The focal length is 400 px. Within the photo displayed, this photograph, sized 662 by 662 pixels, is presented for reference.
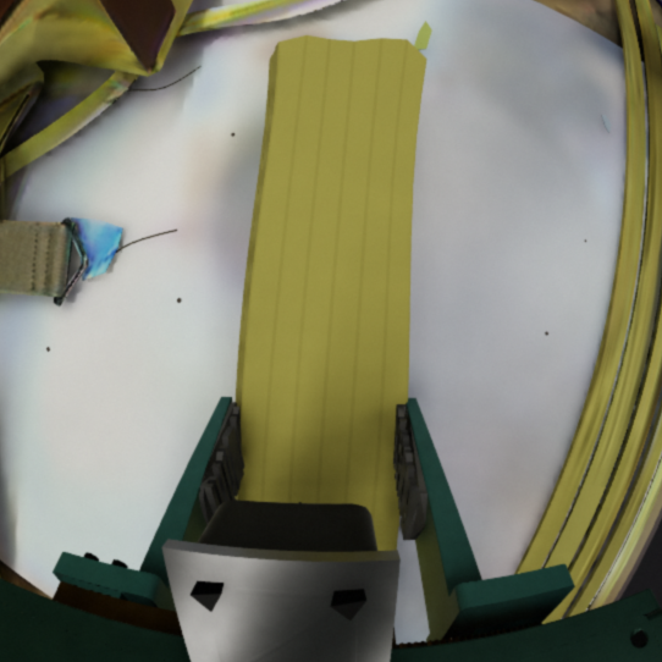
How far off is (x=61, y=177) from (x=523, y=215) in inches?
9.39

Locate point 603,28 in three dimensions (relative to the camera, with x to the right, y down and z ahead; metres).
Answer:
(0.185, -0.205, 0.166)

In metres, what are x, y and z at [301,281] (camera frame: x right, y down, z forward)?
(-0.010, -0.016, 0.129)

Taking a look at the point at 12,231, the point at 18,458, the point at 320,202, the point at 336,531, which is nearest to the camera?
the point at 336,531

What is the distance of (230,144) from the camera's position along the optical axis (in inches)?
6.58

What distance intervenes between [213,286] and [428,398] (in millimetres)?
107

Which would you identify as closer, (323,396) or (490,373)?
(323,396)

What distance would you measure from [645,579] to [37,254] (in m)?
1.79

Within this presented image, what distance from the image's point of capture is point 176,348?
0.17 meters

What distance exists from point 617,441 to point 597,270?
0.293 feet

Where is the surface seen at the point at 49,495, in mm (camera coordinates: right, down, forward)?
(-161, 94, 173)

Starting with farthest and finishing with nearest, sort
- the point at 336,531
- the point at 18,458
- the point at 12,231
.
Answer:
1. the point at 18,458
2. the point at 12,231
3. the point at 336,531

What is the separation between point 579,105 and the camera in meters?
0.16

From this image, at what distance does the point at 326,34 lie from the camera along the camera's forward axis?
16.5 cm

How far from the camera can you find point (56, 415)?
0.17 meters

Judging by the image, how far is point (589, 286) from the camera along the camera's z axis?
6.52 inches

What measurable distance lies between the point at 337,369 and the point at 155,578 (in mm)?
87

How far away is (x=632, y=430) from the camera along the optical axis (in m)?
0.16

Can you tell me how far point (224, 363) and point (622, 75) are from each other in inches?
11.29

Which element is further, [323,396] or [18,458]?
[18,458]

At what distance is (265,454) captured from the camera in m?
0.14

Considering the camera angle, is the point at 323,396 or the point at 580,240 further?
the point at 580,240

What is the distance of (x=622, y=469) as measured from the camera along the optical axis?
0.16 metres
